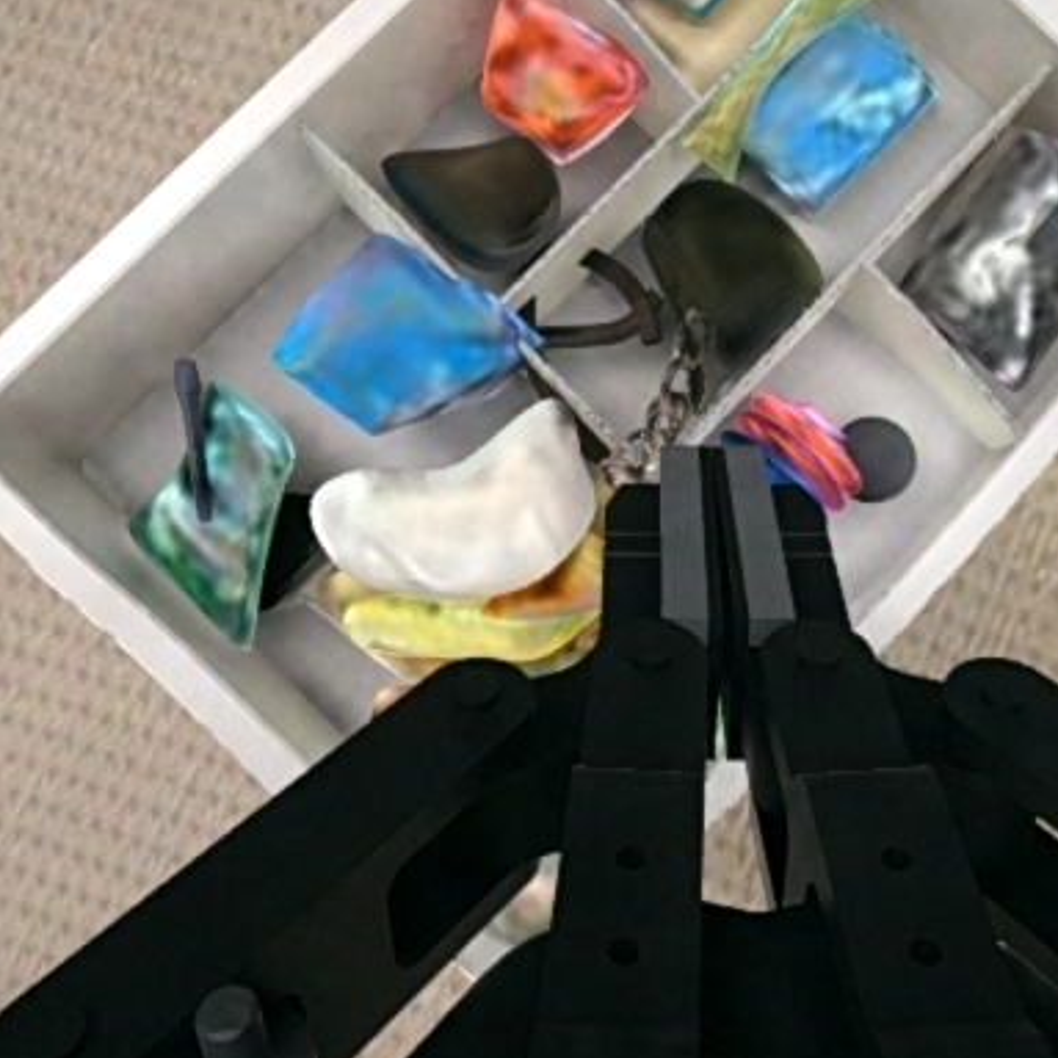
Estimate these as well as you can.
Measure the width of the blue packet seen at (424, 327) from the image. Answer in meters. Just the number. 0.037
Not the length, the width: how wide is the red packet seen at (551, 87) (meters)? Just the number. 0.031
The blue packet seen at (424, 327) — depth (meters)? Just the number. 0.248
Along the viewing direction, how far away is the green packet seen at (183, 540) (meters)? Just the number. 0.249
